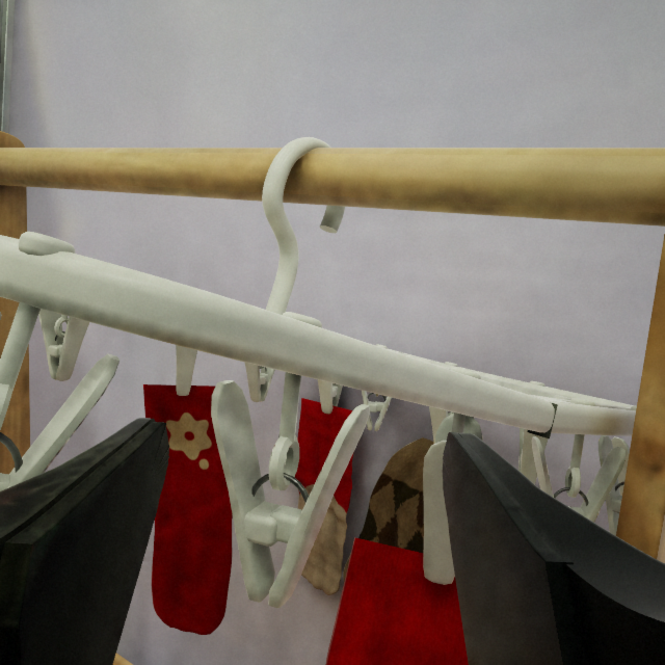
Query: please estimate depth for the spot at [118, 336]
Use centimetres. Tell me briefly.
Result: Measured from the camera, the spot at [118, 336] is 77.2 cm away.
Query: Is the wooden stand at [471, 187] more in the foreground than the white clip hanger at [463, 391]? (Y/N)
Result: N.
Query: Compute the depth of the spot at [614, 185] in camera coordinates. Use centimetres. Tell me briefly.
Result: Seen from the camera, the spot at [614, 185] lies at a depth of 25.1 cm.
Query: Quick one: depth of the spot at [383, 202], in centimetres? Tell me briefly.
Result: The range from the camera to the spot at [383, 202] is 31.8 cm.
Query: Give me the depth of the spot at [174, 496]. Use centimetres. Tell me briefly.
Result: In this image, the depth of the spot at [174, 496] is roughly 52.0 cm.
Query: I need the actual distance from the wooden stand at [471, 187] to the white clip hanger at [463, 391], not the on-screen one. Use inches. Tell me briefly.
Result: From the wooden stand at [471, 187] to the white clip hanger at [463, 391] it is 5.0 in.
